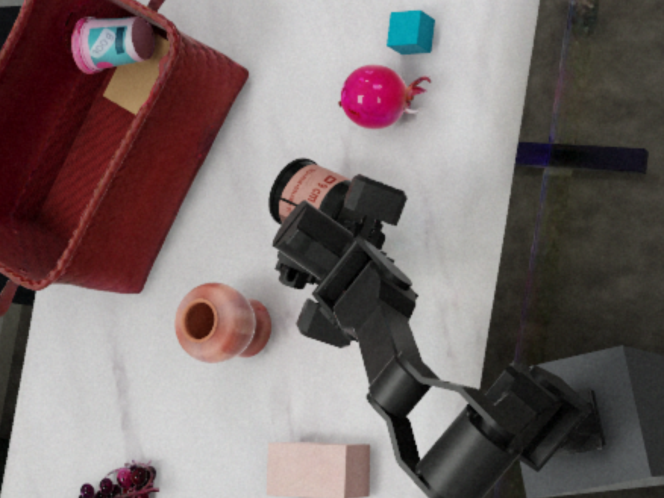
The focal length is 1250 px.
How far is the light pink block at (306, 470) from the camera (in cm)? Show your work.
Physical size ≈ 11.8 cm
Edges: (267, 470), (369, 470)
Apparent size = 369 - 267 = 102 px
Distance from the camera = focal length · physical size / apparent size = 1250 · 11.8 / 102 = 144.6 cm
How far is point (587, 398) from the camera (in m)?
1.32
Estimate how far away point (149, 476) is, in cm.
156.0
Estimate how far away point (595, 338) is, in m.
2.09
